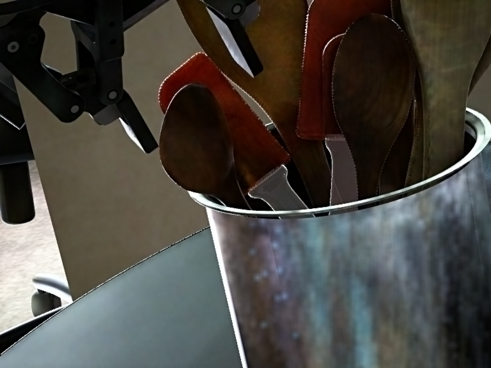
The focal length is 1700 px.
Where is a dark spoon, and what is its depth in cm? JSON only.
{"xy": [366, 49], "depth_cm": 81.0}
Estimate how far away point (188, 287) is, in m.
1.103
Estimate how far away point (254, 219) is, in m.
0.748
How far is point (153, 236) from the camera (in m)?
1.732
